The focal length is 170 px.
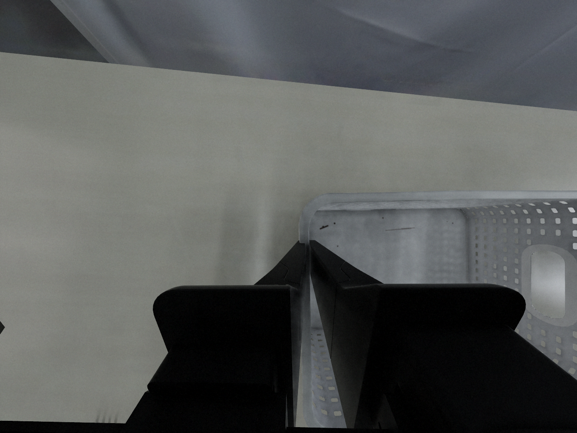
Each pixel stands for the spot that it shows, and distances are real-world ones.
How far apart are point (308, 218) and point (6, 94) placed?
1.350 feet

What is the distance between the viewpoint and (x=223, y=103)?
0.745 ft

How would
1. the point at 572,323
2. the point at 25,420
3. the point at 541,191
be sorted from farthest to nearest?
the point at 25,420, the point at 572,323, the point at 541,191

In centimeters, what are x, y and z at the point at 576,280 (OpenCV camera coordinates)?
(21.7, 4.8, 12.8)

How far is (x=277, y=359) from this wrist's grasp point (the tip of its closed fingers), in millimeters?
71

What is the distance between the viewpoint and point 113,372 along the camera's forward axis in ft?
0.581

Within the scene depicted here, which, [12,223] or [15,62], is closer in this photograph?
[12,223]

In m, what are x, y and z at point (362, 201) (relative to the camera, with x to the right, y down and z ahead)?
(0.044, -0.009, 0.101)

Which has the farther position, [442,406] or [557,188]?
[557,188]

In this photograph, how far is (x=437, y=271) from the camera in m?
0.196

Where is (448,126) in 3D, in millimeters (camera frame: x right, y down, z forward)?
(228, -127, 241)

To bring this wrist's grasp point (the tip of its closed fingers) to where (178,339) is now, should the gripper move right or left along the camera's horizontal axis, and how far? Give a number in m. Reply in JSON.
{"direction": "left", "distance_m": 0.036}

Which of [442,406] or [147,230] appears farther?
[147,230]

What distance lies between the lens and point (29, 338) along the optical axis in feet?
0.581

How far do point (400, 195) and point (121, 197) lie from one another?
285 mm

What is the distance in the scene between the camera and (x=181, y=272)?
19.4cm

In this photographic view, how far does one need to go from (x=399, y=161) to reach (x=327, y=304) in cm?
23.7

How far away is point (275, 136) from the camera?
22.4cm

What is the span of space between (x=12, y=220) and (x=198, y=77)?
10.78 inches

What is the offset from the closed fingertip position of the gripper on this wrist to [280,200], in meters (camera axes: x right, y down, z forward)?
(-0.021, -0.040, 0.105)

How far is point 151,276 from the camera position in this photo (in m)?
0.192

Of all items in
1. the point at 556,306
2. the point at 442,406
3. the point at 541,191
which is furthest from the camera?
the point at 556,306

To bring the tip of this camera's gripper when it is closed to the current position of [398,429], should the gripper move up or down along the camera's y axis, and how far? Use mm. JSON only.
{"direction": "down", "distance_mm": 16}

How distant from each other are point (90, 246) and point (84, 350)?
0.109 m

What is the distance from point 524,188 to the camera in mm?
234

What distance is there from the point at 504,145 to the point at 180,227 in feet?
1.486

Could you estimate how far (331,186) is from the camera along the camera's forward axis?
21.9cm
